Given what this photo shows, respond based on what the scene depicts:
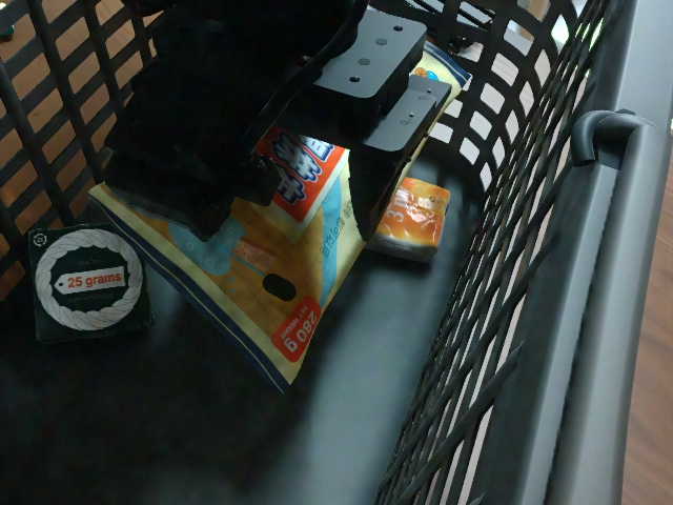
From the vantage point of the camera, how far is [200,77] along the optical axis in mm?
254

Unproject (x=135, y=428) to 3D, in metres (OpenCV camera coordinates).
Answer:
(-0.108, 0.095, 0.370)

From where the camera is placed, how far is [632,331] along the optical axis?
131 millimetres

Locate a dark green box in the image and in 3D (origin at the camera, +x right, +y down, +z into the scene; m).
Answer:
(106,300), at (-0.128, 0.027, 0.382)

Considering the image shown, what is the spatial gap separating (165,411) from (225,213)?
16.3cm

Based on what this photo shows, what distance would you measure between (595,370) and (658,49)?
119 mm

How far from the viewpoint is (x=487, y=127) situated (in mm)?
580

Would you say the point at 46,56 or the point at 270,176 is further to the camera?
the point at 46,56

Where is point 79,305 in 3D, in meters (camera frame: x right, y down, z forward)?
(-0.142, 0.029, 0.379)

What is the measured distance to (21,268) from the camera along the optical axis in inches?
17.94

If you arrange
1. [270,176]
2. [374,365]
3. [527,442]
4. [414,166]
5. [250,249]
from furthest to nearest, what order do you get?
[414,166]
[374,365]
[250,249]
[270,176]
[527,442]

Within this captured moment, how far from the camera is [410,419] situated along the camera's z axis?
345 mm

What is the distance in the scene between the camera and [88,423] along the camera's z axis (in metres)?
0.37

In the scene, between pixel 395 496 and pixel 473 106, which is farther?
pixel 473 106

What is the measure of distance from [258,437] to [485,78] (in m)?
0.27

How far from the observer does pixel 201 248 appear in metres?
0.31

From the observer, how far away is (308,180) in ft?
1.07

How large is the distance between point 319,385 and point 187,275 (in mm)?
113
